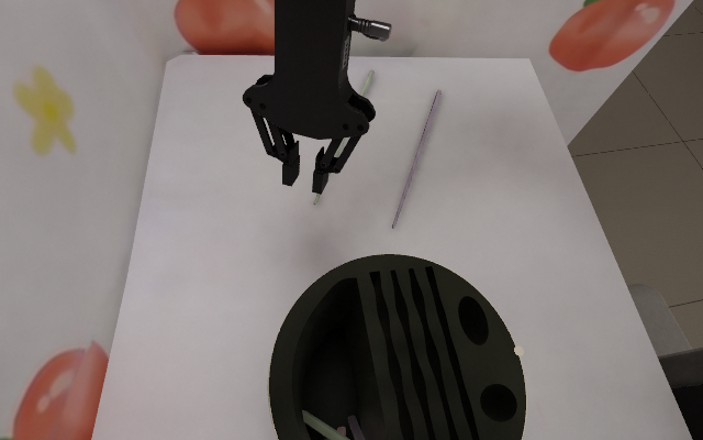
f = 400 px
- spatial distance the surface at 580,365 to the surface at 426,435: 30.1 cm
- camera proximity the surface at 347,289 vs the surface at 426,435: the surface at 426,435
- true distance the pale green chopstick at 321,426 to the surface at 459,75: 53.3 cm
- distance from the surface at 455,94 to the surface at 610,360: 39.8 cm
